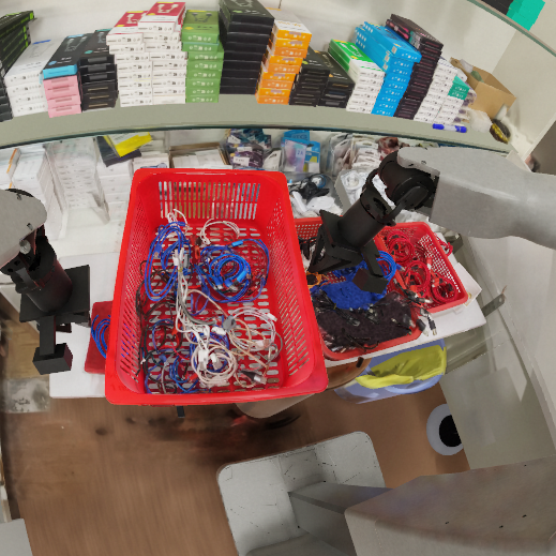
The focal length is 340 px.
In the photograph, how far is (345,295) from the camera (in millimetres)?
585

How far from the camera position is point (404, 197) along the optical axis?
0.403 metres

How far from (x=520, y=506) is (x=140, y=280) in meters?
0.604

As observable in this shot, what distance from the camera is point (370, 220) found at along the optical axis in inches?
17.68

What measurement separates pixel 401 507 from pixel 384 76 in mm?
748

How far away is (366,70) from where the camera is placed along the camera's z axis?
0.555 m

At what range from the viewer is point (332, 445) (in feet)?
3.147

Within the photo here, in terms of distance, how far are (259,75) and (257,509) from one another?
3.549 ft

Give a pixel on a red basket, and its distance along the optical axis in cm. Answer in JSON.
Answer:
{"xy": [138, 226], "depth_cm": 54.0}

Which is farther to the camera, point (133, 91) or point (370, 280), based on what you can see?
point (133, 91)

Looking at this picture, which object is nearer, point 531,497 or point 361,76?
point 531,497

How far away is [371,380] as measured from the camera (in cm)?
88.8

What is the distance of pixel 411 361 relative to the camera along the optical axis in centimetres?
101.6

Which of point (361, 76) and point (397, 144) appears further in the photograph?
point (397, 144)

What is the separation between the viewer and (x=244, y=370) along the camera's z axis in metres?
0.519

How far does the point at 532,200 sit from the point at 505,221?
47mm

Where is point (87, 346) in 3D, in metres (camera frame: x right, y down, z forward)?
(-0.317, 0.118, 0.491)

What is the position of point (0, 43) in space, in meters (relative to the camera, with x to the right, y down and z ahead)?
(-0.474, -0.379, 0.325)
